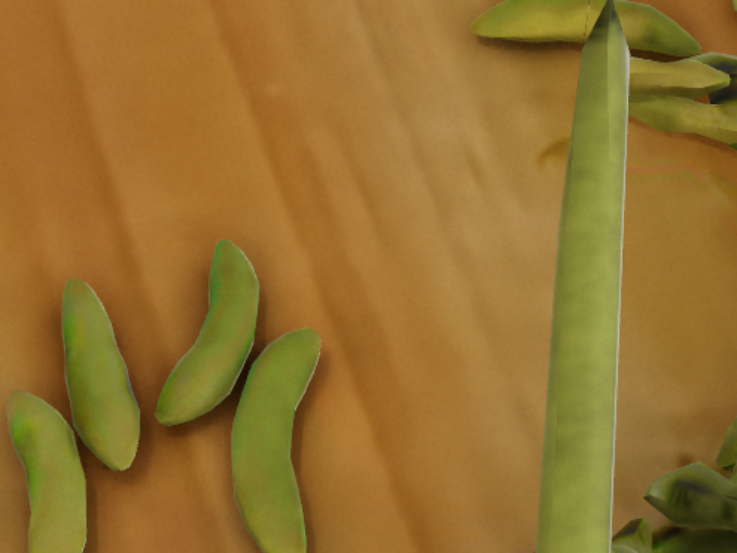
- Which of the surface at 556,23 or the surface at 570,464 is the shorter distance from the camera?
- Between the surface at 556,23 and the surface at 570,464, the one more in the foreground is the surface at 570,464.
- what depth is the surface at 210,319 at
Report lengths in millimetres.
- From where the picture was taken, the surface at 210,319 is about 605 millimeters away.
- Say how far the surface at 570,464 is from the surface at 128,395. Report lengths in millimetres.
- In the real scene, the surface at 570,464 and the surface at 128,395 are separated by 135 millimeters, point to point.
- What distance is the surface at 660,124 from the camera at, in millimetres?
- In camera coordinates, the surface at 660,124 has a depth of 659 millimeters.
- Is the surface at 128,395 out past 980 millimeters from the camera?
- no
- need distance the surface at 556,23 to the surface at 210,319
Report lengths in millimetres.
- The surface at 556,23 and the surface at 210,319 sit about 118 millimeters from each other.
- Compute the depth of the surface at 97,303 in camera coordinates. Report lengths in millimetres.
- The scene depth at the surface at 97,303 is 606 millimeters.
